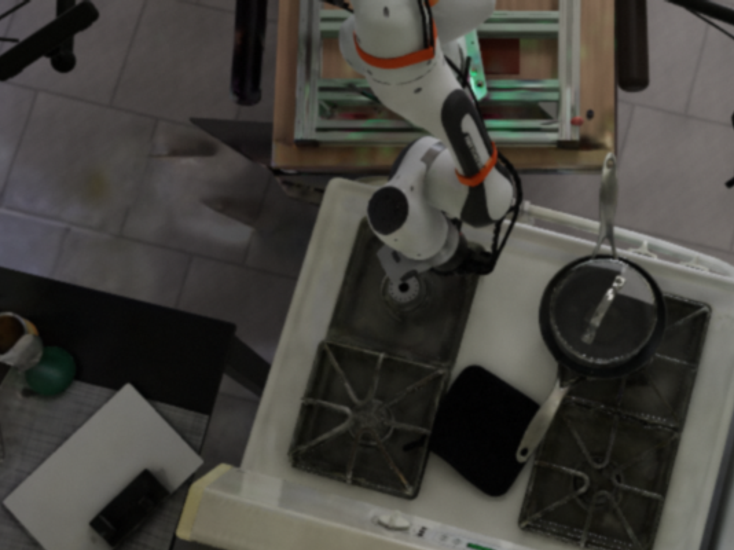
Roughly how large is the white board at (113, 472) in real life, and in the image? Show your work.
Actual span ≈ 30.1 cm
Edge pixels: (39, 543), (167, 422)
Span in pixels = √((167 - 39)² + (543 - 422)²) = 176 px
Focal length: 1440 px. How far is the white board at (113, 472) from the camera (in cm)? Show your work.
Depth = focal length · actual span / span in pixels = 1440 · 30.1 / 176 = 246.3 cm
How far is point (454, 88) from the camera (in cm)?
198.2
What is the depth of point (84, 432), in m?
2.548
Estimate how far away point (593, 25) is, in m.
2.631
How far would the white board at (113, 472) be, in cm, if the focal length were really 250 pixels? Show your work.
Depth = focal length · actual span / span in pixels = 250 · 30.1 / 176 = 42.8 cm
